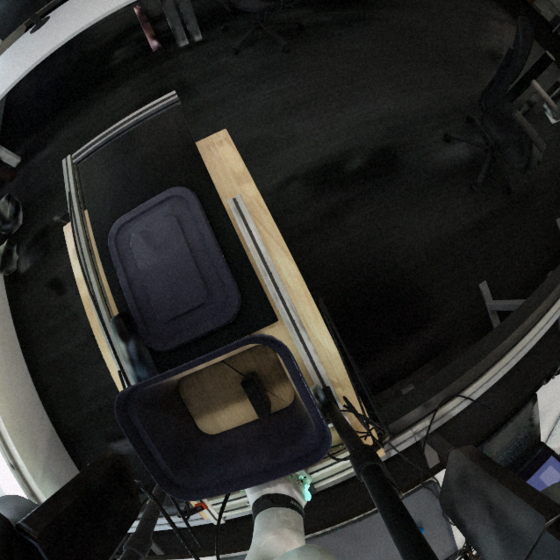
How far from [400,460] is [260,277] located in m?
1.507

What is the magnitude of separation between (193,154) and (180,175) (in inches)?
2.79

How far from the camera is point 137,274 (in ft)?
2.145

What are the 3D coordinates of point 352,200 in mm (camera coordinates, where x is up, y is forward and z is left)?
(438, 1441, -399)

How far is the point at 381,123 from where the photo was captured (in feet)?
4.864

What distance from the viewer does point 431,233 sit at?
56.17 inches

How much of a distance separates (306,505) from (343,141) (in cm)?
223.6

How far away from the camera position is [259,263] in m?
0.643

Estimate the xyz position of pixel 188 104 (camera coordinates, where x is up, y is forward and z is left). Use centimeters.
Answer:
(116.0, 150.0, 60.8)

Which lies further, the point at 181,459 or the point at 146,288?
the point at 146,288

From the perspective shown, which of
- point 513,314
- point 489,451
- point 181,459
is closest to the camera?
point 181,459

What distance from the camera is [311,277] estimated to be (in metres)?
1.410

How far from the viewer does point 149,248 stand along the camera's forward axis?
65.2cm

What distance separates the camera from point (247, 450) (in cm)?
53.3

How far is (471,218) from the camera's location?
1.434 meters

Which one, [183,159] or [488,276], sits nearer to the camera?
[183,159]

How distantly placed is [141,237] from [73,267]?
281 mm
